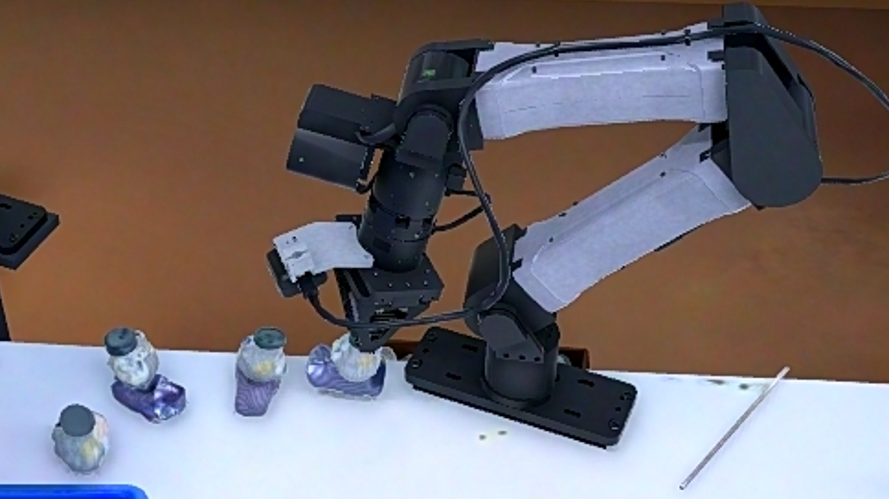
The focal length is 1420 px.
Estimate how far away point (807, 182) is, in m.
1.021
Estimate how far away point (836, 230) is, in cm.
264.5
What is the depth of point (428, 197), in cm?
111.5
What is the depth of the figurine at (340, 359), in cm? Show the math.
True span ≈ 7.0 cm
Edge pixels: (310, 354), (387, 368)
Span in pixels = √((387 - 310)² + (368 - 354)²) = 78 px
Depth = focal length × true span / span in pixels = 1420 × 7.0 / 78 = 127.4 cm
